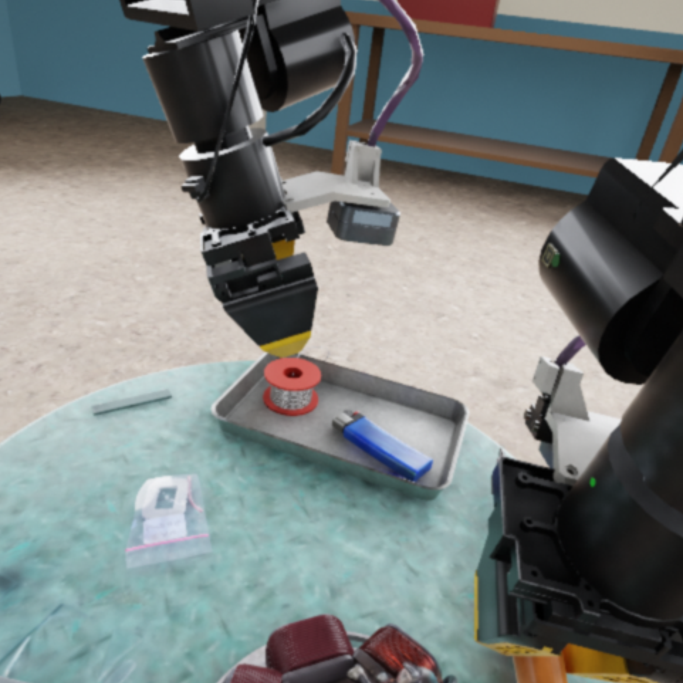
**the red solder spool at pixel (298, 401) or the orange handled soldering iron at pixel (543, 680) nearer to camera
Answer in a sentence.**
Of the orange handled soldering iron at pixel (543, 680) and the red solder spool at pixel (298, 401), the one nearer the lens is the orange handled soldering iron.

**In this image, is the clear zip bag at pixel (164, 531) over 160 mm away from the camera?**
yes

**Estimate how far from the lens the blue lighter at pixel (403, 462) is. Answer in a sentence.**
The camera depth at the blue lighter at pixel (403, 462) is 389 mm.

